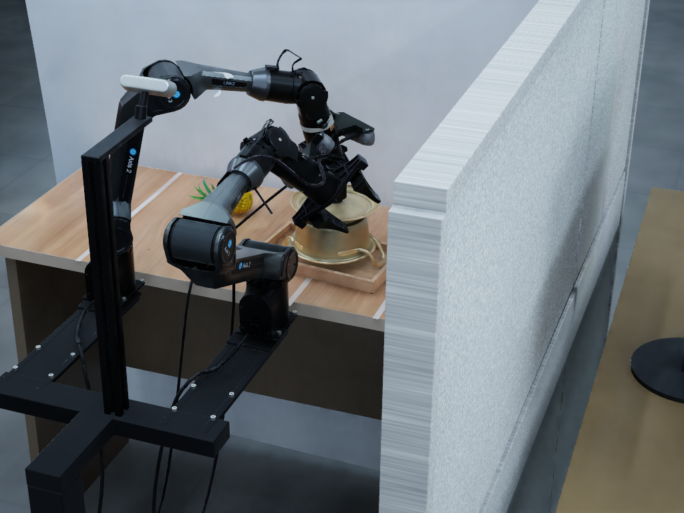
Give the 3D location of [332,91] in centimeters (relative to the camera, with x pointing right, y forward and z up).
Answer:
(-1.8, 260.7, 33.5)

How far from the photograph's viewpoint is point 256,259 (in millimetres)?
2088

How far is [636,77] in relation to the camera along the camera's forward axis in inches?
106.26

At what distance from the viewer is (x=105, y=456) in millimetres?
3089

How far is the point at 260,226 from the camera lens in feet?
8.556

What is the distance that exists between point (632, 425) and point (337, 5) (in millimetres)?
1014

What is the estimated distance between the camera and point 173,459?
123.50 inches

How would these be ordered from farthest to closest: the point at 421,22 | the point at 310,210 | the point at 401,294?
the point at 421,22
the point at 310,210
the point at 401,294

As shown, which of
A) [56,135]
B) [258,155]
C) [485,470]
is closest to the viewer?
[485,470]

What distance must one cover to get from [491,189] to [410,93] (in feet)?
3.682

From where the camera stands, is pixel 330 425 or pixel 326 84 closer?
pixel 326 84

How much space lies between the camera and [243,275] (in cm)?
205.1

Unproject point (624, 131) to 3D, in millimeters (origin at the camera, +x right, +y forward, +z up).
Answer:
(588, 2672, 259)

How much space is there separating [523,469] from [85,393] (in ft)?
2.366

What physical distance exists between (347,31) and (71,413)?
950 mm

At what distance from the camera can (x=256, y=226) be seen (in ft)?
8.564

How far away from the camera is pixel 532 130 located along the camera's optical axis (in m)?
1.644

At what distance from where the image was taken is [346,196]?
2.407 meters

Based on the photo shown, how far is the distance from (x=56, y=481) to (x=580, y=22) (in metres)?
1.023

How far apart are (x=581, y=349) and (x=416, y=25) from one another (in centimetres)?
72.9

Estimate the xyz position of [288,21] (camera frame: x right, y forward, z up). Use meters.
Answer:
(-0.107, 2.561, 0.469)

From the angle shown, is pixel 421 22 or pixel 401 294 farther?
pixel 421 22
